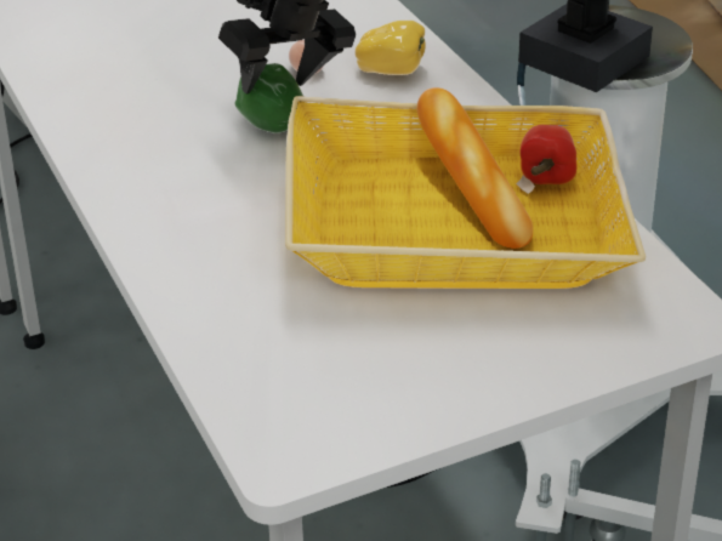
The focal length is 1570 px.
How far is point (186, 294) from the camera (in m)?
1.799
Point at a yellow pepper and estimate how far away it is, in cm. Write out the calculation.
Position in the image: (375, 47)
Edges: (355, 47), (425, 47)
Span in the image = 425 - 355 = 70 px
True span ≈ 9.7 cm
Distance = focal length × true span / span in the image = 1570 × 9.7 / 70 = 217.6 cm
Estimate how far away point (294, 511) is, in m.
1.534
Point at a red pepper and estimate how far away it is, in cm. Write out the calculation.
Position in the image: (547, 149)
Edges: (548, 125), (548, 184)
Span in the image = 184 - 125 = 59 px
True span ≈ 7.2 cm
Distance = focal length × true span / span in the image = 1570 × 7.2 / 59 = 191.6 cm
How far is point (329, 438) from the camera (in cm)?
159.7
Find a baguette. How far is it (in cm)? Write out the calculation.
Position in the image: (509, 214)
Edges: (454, 180), (492, 157)
Span in the image = √((492 - 454)² + (180 - 157)²) = 44 px
True span ≈ 5.3 cm
Distance = focal length × true span / span in the image = 1570 × 5.3 / 44 = 189.1 cm
